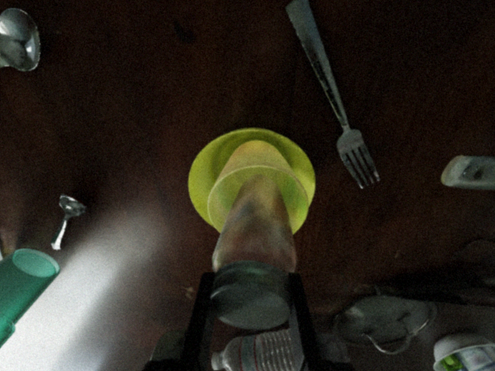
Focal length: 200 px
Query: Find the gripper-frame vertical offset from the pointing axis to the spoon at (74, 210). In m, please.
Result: Move 0.06 m down.
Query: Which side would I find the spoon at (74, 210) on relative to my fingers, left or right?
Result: Should be left.
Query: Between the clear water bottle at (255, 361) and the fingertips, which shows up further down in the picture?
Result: In the picture, the clear water bottle at (255, 361) appears further down.
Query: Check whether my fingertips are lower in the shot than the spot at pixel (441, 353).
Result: No.
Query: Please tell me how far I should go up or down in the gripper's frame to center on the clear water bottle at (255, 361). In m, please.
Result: You'd move 0.36 m down.
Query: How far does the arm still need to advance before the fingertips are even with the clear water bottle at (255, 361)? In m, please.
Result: Around 0.08 m to go.
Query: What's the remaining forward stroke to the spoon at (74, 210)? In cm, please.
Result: Approx. 13 cm.
